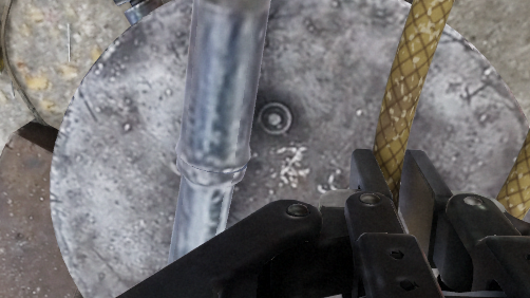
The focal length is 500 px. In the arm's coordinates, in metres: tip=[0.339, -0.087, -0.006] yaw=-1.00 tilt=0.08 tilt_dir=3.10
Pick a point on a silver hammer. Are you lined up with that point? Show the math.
Silver hammer: pixel (214, 30)
Where the gripper would land: (368, 113)
Offset right in the image ≈ -0.062 m
Offset up in the image ≈ 0.041 m
Image right, in the arm's axes = (cos(yaw), sin(yaw)) = (cos(-1.00), sin(-1.00)) = (0.540, -0.841)
Image up, in the arm's axes = (-sin(yaw), cos(yaw)) = (0.841, 0.540)
Move = offset right · image right + offset up · image up = -0.062 · (0.540, -0.841) + 0.041 · (0.841, 0.540) = (0.001, 0.074) m
New position = tip + move = (0.339, -0.087) + (0.001, 0.074) = (0.340, -0.013) m
Length of the move = √(0.001² + 0.074²) = 0.074 m
Lined up (within 0.02 m)? 0.074 ≥ 0.02, so no
